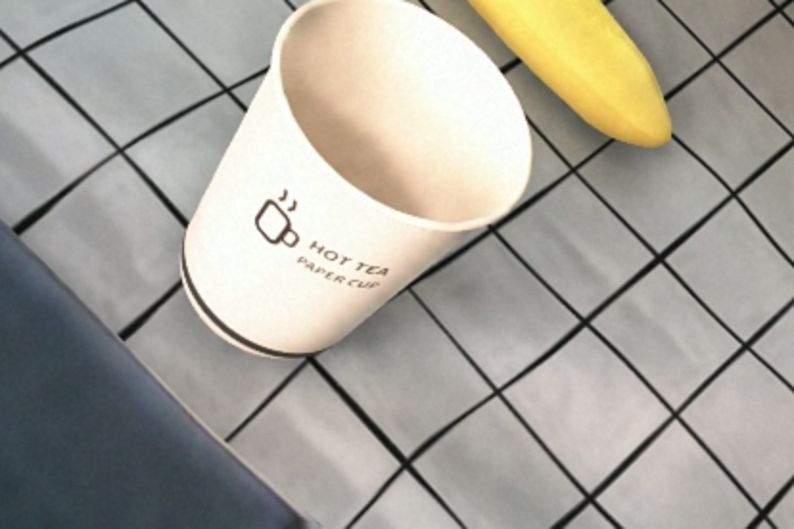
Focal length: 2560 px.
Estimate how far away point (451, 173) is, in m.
0.689
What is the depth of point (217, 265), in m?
0.668
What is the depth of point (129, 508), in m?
0.632
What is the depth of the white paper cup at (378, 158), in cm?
67.9
